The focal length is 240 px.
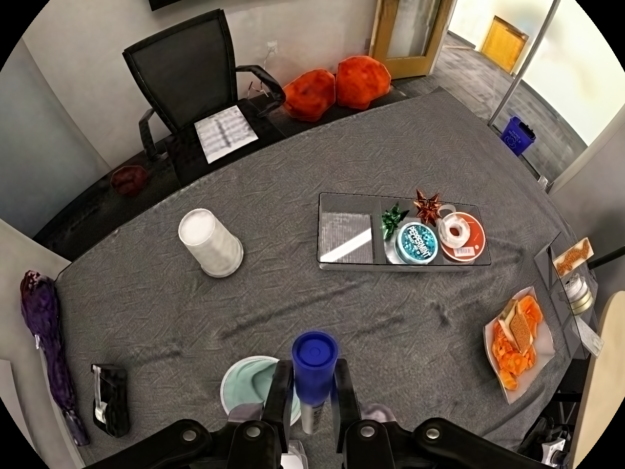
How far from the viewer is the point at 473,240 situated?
387mm

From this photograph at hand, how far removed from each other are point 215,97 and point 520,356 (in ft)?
4.60

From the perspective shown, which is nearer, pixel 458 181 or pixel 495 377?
pixel 495 377

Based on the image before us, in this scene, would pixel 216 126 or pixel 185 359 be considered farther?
pixel 216 126

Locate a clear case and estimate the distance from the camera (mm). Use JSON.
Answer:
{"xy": [558, 302], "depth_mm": 358}

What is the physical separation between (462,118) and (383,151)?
0.39 m

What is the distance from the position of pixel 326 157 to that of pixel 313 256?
239mm

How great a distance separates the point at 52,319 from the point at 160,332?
1.075ft

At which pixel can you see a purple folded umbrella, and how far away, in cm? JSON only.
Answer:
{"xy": [46, 289], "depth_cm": 31.7}

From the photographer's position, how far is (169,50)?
66.4 cm

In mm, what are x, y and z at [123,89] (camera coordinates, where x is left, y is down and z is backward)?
(1135, -871, -953)

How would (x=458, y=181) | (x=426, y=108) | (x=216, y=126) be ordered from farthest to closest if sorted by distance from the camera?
(x=216, y=126), (x=426, y=108), (x=458, y=181)

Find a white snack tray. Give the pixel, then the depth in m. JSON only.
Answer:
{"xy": [544, 341], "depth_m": 0.311}

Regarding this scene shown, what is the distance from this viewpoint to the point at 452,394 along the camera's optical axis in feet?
1.06

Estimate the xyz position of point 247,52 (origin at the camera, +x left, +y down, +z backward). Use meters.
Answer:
(0.432, -1.210, -1.253)

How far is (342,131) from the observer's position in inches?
22.52

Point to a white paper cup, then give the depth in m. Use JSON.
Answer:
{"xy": [220, 257], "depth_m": 0.363}

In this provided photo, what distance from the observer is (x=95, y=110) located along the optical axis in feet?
3.01

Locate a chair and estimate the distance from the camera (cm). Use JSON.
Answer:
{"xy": [193, 67], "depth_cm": 77.9}

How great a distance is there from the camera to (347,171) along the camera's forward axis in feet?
1.69

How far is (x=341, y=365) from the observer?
8.9 centimetres

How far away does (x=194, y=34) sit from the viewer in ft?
2.23
